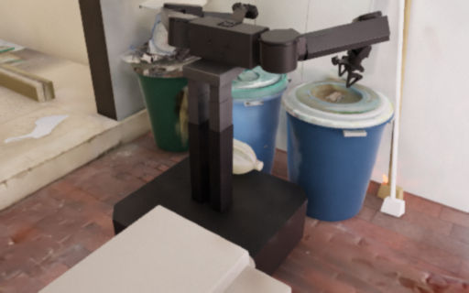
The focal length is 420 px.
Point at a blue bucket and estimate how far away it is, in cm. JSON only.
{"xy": [335, 157], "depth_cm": 175.5}
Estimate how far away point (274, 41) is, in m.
1.294
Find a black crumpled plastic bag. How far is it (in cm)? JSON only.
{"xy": [179, 54], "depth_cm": 223.3}
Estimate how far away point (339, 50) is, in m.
1.403
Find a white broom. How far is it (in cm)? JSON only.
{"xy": [389, 206], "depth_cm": 200.4}
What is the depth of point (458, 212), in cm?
203.2
